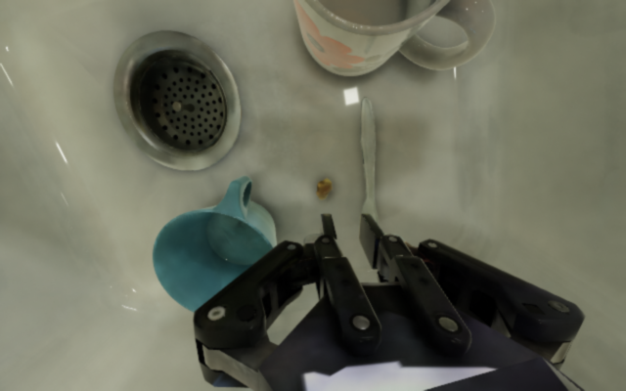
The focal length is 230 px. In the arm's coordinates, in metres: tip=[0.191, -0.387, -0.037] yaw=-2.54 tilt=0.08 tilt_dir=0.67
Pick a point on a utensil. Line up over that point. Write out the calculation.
Utensil: pixel (367, 121)
Spot straight below the gripper: (338, 200)
Error right in the image ≈ 0.021 m
Error up in the image ≈ 0.073 m
Image right, in the arm's axes = (cos(yaw), sin(yaw)) = (cos(-2.54), sin(-2.54)) = (-0.824, -0.566)
Image up, in the arm's axes = (-sin(yaw), cos(yaw)) = (0.566, -0.824)
Move = error right · image right + error up · image up = 0.021 · (-0.824, -0.566) + 0.073 · (0.566, -0.824) = (0.024, -0.072) m
Goal = tip + move = (0.191, -0.387) + (0.024, -0.072) = (0.215, -0.459) m
Distance to move = √(0.024² + (-0.072)²) = 0.076 m
Lined up before the move (within 0.02 m)? 0.076 ≥ 0.02, so no
